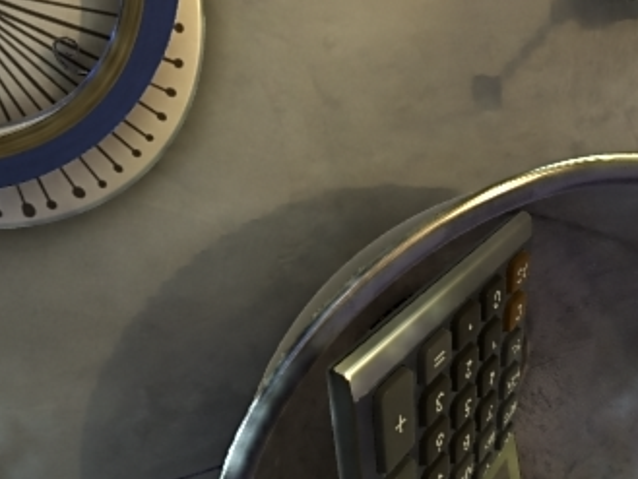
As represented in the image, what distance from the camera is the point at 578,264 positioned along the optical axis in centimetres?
21.2

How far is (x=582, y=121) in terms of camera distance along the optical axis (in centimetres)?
21.4

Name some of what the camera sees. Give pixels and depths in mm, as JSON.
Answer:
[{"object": "grey calculator", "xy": [415, 398], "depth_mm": 142}]

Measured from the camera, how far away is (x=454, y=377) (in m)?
0.155

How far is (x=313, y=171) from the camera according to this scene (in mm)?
193

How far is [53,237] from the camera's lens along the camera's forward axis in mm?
179

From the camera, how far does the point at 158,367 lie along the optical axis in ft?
0.645

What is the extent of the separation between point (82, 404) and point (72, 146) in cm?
8.8

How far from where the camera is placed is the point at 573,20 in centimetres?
20.3

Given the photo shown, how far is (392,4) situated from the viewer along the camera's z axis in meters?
0.186

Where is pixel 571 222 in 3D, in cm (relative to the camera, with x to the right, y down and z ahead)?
(8.7, -0.4, 19.5)

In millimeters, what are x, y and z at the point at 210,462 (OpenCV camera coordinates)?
(-36, 81, 211)
